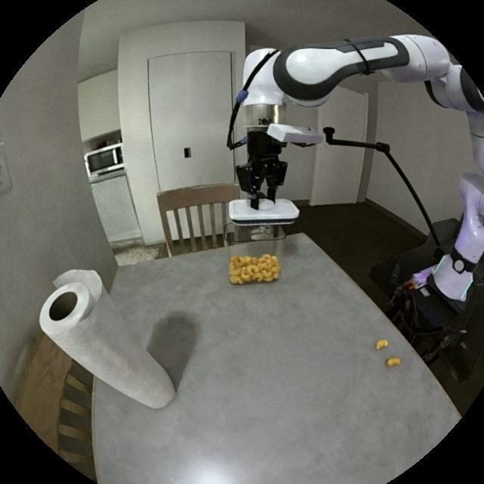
<question>How long is the white lid, as best you can tell? A rough figure will do.</question>
<answer>16 cm.</answer>
<question>Of the two, the chair at <187, 193> and the white paper towel roll, which is closest to the camera?</question>
<answer>The white paper towel roll.</answer>
